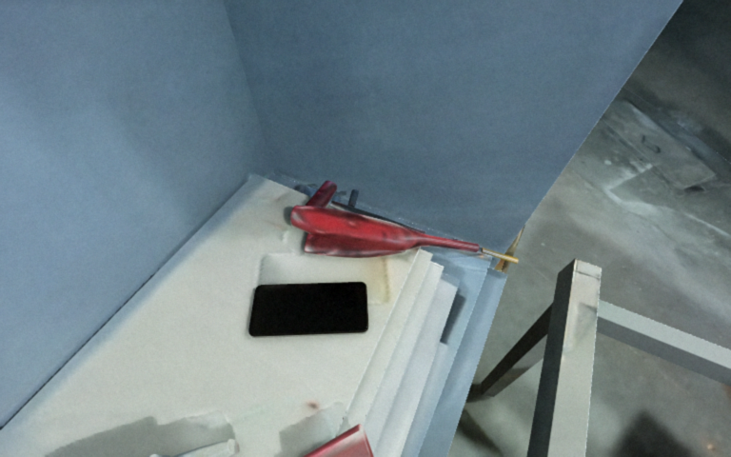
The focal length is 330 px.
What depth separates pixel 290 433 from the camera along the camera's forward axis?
13.52 inches

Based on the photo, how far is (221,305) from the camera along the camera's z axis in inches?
16.66

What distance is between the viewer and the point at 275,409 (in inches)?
14.01

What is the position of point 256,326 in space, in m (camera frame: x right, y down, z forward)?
(-0.133, 0.119, 0.399)

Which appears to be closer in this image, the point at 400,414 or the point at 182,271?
the point at 400,414

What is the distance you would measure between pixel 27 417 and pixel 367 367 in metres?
0.37

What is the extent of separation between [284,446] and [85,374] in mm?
246

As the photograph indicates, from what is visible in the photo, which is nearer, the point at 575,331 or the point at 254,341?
the point at 254,341

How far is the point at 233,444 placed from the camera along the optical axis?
310 millimetres

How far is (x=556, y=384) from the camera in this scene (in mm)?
422

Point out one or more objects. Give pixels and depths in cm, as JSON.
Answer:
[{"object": "black phone", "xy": [282, 303], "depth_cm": 41.6}]

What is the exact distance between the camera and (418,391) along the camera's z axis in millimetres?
409

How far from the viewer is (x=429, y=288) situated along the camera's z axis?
1.553ft

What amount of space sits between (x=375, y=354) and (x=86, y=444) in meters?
0.31

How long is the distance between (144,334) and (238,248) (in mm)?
152

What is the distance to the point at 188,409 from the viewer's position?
0.35 metres

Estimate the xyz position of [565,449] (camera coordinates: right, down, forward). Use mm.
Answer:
(233, 257, 380)

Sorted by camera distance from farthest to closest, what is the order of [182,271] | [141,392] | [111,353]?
[182,271] → [111,353] → [141,392]
